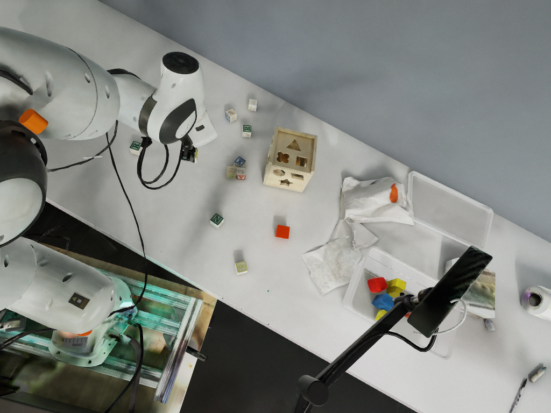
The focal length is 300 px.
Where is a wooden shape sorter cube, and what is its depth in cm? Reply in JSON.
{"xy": [307, 152], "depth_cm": 93.9}
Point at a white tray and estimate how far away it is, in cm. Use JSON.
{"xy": [442, 218], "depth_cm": 109.0}
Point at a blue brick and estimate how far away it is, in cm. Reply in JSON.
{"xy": [386, 300], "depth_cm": 85.9}
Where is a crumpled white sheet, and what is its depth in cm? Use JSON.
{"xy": [324, 266], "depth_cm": 93.0}
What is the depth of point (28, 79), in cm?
27.4
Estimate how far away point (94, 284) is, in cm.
49.5
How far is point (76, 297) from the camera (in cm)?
47.2
